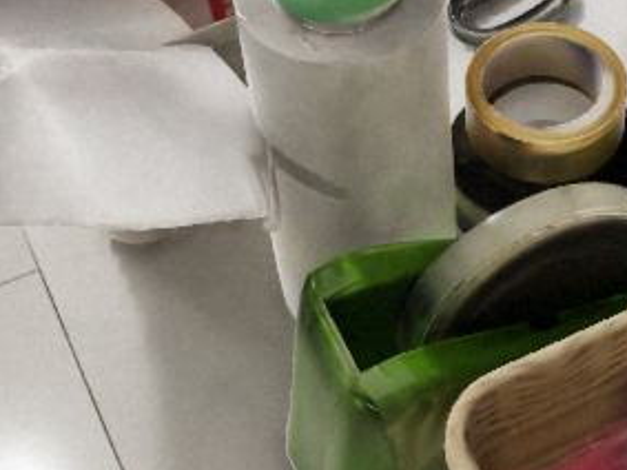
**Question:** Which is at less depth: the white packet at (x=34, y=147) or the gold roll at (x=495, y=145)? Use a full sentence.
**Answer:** In this photo, of the white packet at (x=34, y=147) and the gold roll at (x=495, y=145), the one closer to the camera is the white packet.

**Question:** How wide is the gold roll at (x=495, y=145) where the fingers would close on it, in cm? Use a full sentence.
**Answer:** The width across the gold roll at (x=495, y=145) works out to 6.3 centimeters.

